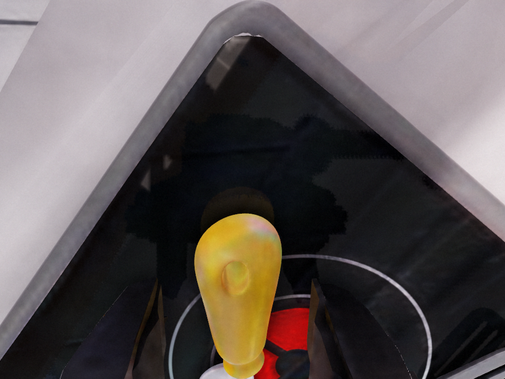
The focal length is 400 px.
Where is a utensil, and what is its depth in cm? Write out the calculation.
Position in the image: (221, 267)
Edges: (201, 296), (274, 296)
Size in the image = 274 − 201 = 73 px
Real size ≈ 2.0 cm
Distance = focal length × real size ÷ size in the image = 400 × 2.0 ÷ 73 = 11.0 cm
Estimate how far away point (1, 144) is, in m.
0.116
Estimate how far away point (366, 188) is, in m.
0.116
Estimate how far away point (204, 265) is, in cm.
10.5
